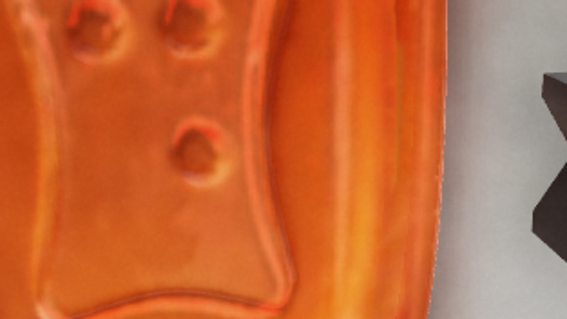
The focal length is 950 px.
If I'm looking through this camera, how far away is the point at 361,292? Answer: 148 millimeters.
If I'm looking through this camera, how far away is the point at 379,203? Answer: 144 millimeters.
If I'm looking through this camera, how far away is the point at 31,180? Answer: 137 millimeters.
